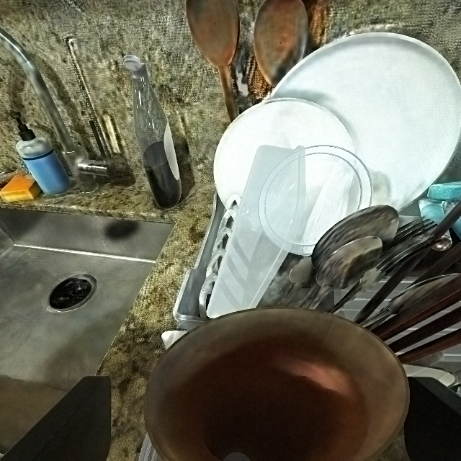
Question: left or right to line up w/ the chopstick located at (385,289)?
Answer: Right

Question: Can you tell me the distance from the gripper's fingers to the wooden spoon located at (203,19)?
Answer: 0.441 m

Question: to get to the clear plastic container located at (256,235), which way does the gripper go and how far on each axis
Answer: Right: 0.012 m / up: 0.046 m / forward: 0.115 m

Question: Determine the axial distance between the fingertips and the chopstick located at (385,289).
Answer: 0.120 m

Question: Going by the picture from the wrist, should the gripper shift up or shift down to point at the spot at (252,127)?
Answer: Up

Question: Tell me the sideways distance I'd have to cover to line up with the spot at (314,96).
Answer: Right: 0.105 m

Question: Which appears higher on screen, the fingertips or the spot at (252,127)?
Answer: The spot at (252,127)

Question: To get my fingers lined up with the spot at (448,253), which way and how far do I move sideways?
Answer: Right: 0.138 m

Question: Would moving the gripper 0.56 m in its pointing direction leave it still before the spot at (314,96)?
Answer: No

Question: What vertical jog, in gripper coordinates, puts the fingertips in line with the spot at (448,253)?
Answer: Up: 0.035 m

